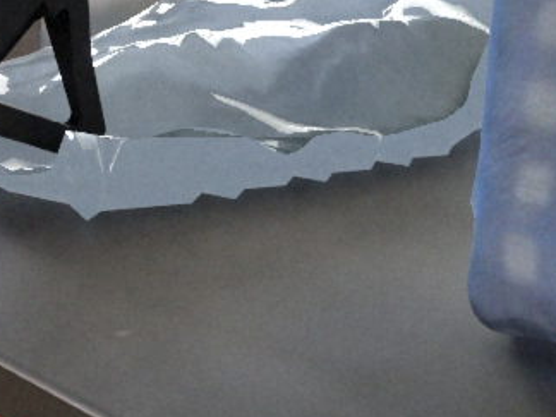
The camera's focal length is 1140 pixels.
Input: Report the depth value at the spot at pixel 31,96.
Output: Looks like 41.9 cm.
Input: Okay, the spot at pixel 11,11 versus the spot at pixel 433,71: which one's closer to the camera?
Output: Looks like the spot at pixel 11,11.
Input: In this image, which is closer: the spot at pixel 96,172 or the spot at pixel 388,81?
Output: The spot at pixel 96,172 is in front.
Input: What's the distance to the spot at pixel 2,84 from the camera position?
Output: Depth: 42.5 cm.
Input: How far would I have to move to get from the spot at pixel 11,11 to the spot at pixel 285,169 in a straight line?
Output: Somewhere around 11.9 cm.
Input: Could you tell me how far apart the spot at pixel 96,172 and the spot at pixel 433,71 really are?
Output: Around 16.2 cm.
